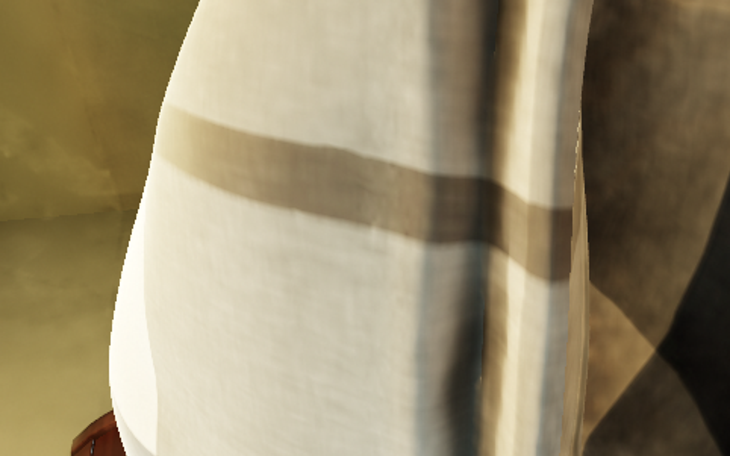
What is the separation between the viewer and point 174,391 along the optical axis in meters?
0.120

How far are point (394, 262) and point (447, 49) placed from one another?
0.025m

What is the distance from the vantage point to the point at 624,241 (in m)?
0.155

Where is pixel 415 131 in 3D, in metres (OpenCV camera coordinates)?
(0.005, -0.010, 0.067)

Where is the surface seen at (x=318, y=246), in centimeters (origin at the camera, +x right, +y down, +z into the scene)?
(-0.6, 0.3, 7.7)

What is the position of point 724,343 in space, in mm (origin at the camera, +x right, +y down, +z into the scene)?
(74, 24, 125)

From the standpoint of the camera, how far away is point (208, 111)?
8.1cm

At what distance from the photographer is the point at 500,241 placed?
7.2cm

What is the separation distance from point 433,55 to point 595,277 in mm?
122

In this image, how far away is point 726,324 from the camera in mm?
125

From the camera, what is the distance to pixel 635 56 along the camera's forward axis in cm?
13.5

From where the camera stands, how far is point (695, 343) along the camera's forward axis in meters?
0.134

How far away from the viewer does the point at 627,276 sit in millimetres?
155

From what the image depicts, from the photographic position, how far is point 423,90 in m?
0.065

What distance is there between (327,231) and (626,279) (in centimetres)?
10.8
